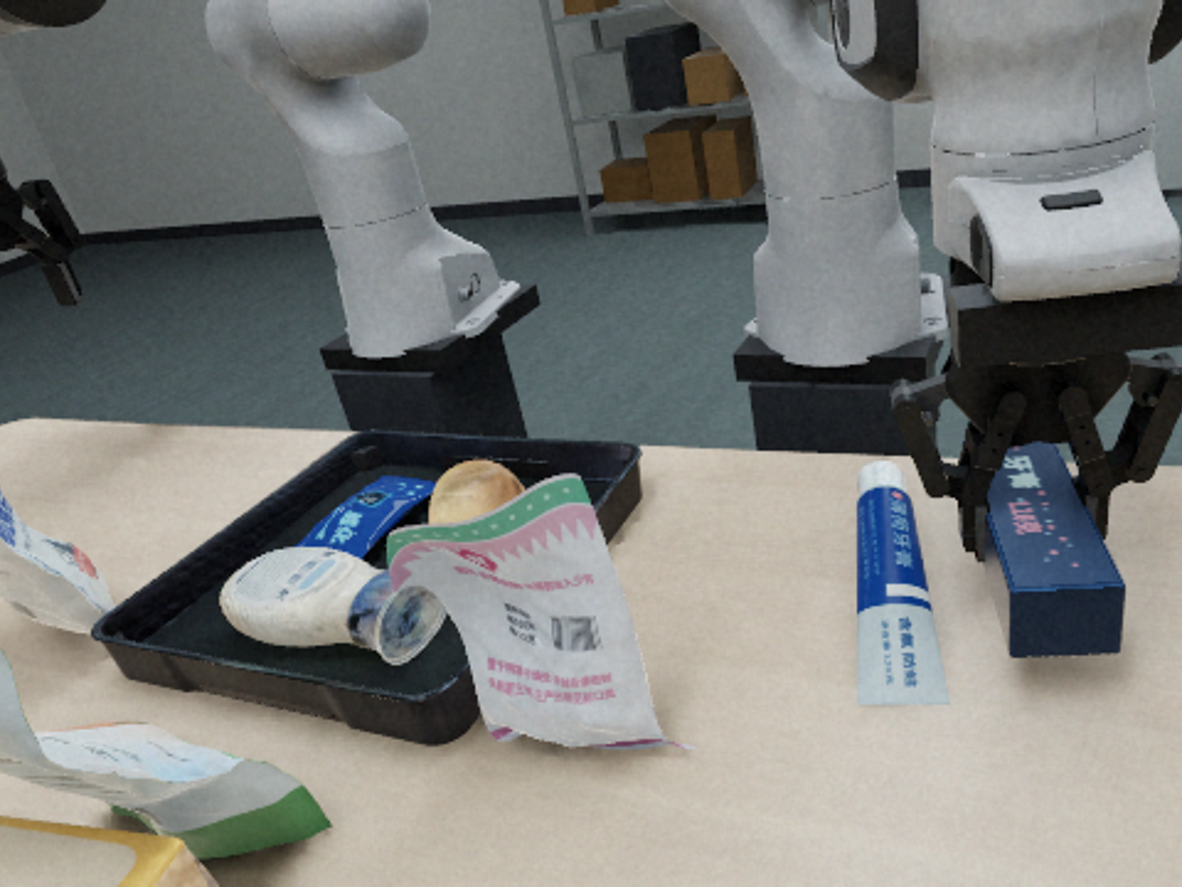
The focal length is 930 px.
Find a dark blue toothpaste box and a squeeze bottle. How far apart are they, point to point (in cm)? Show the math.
Dark blue toothpaste box: at (1062, 570), depth ≈ 42.7 cm
Squeeze bottle: at (348, 609), depth ≈ 55.0 cm
Difference across the image ≈ 37.2 cm
Depth difference = 55.0 - 42.7 = 12.3 cm
Straight-line distance = √(difference across the image² + depth difference²) = √(37.2² + 12.3²) = 39.2 cm
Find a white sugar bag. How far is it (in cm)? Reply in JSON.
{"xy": [20, 558], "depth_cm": 55.8}
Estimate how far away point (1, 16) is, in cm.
67.4
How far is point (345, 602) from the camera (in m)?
0.55
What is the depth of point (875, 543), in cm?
54.7
